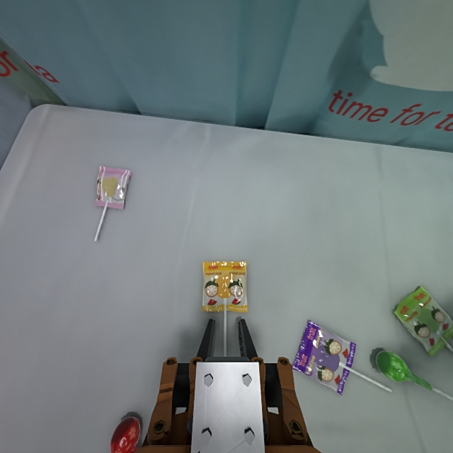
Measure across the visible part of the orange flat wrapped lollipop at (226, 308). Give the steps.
Physical span ≈ 5.7 cm
Endpoints: (201, 309), (247, 308)
Span in pixels = √((247 − 201)² + (309 − 308)²) = 46 px
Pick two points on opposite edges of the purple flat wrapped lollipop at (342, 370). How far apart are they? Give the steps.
Physical span ≈ 5.5 cm
Endpoints: (333, 389), (355, 345)
Span in pixels = √((355 − 333)² + (389 − 345)²) = 49 px
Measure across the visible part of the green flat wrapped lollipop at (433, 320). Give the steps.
Physical span ≈ 5.0 cm
Endpoints: (414, 337), (445, 311)
Span in pixels = √((445 − 414)² + (337 − 311)²) = 40 px
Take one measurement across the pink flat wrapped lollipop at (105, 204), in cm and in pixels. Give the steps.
Physical span ≈ 4.1 cm
Endpoints: (94, 202), (123, 207)
Span in pixels = √((123 − 94)² + (207 − 202)²) = 29 px
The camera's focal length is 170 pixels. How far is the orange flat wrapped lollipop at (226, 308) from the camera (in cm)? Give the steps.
Depth = focal length × physical span / span in pixels = 170 × 5.7 / 46 = 21.1 cm
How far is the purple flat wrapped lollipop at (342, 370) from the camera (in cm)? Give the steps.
Depth = focal length × physical span / span in pixels = 170 × 5.5 / 49 = 19.1 cm
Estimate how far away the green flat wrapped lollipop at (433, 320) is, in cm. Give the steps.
Depth = focal length × physical span / span in pixels = 170 × 5.0 / 40 = 21.2 cm
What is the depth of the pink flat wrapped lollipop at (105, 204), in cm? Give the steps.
Depth = focal length × physical span / span in pixels = 170 × 4.1 / 29 = 24.0 cm
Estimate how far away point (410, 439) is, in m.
0.181
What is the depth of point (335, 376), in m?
0.188
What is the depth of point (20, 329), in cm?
20.3
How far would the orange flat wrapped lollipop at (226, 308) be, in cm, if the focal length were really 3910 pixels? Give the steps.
Depth = focal length × physical span / span in pixels = 3910 × 5.7 / 46 = 484.5 cm
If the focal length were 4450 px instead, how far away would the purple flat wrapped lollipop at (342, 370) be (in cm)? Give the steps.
Depth = focal length × physical span / span in pixels = 4450 × 5.5 / 49 = 499.5 cm
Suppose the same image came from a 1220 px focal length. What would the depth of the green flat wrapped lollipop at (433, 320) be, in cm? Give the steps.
Depth = focal length × physical span / span in pixels = 1220 × 5.0 / 40 = 152.5 cm
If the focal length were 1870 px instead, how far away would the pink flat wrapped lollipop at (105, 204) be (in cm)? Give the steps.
Depth = focal length × physical span / span in pixels = 1870 × 4.1 / 29 = 264.4 cm
